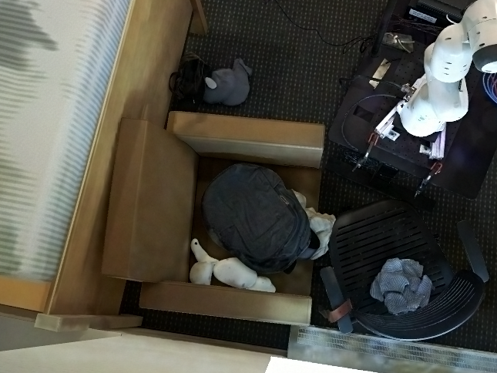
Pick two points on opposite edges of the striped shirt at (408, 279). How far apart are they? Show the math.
Physical size ~ 23.0 cm
Opposite edges: (385, 305), (422, 265)
Apparent size = sqrt((422 - 385)**2 + (305 - 265)**2) = 54 px
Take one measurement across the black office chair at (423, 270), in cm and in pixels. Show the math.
Physical size ~ 60.4 cm
Opposite edges: (331, 261), (489, 278)
Apparent size = sqrt((489 - 331)**2 + (278 - 261)**2) = 159 px
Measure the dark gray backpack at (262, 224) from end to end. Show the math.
Physical size ~ 46.8 cm
Opposite edges: (215, 177), (296, 258)
Apparent size = sqrt((296 - 215)**2 + (258 - 177)**2) = 115 px
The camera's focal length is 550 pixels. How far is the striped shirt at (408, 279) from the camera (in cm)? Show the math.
Depth = focal length * physical size / apparent size = 550 * 23.0 / 54 = 234.3 cm
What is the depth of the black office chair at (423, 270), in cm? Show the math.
Depth = focal length * physical size / apparent size = 550 * 60.4 / 159 = 208.9 cm
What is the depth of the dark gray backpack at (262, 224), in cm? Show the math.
Depth = focal length * physical size / apparent size = 550 * 46.8 / 115 = 223.8 cm
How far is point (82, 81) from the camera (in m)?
1.687
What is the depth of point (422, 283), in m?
2.172
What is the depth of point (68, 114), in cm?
165.5
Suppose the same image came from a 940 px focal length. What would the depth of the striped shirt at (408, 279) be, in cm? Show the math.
Depth = focal length * physical size / apparent size = 940 * 23.0 / 54 = 400.4 cm
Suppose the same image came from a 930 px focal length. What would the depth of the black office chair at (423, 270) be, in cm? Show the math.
Depth = focal length * physical size / apparent size = 930 * 60.4 / 159 = 353.3 cm
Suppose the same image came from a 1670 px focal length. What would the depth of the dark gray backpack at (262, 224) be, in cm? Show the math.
Depth = focal length * physical size / apparent size = 1670 * 46.8 / 115 = 679.6 cm
